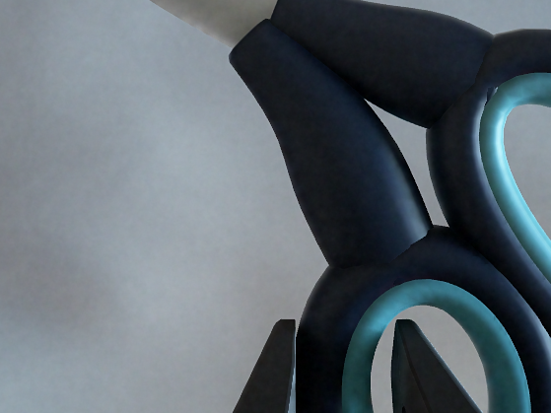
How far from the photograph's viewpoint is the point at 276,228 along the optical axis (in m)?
0.318

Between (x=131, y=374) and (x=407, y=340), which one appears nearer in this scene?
(x=407, y=340)

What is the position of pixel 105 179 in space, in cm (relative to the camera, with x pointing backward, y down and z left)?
(-30.9, -1.1, 6.8)

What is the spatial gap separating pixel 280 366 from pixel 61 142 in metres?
0.217

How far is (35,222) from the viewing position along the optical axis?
0.312 m

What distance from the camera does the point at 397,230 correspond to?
125mm

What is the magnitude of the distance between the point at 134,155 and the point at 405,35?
0.203 m

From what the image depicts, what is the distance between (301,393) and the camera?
0.428 feet

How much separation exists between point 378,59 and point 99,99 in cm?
20.5

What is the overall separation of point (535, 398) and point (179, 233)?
205 mm

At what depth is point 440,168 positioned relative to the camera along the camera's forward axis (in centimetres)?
12.5

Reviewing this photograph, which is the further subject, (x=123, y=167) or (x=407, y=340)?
(x=123, y=167)

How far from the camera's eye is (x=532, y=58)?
12.1 centimetres

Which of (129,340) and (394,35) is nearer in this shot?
(394,35)

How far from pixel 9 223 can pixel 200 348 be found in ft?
0.305

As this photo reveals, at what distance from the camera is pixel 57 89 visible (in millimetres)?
307

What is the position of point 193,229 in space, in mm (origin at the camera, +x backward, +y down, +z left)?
(-315, 9, 33)

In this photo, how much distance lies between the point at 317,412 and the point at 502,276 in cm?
3.8

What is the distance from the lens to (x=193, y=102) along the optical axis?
31.0 cm

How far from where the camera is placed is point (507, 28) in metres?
0.308

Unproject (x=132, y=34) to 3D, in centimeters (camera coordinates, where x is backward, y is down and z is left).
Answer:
(-30.5, -6.8, 5.7)
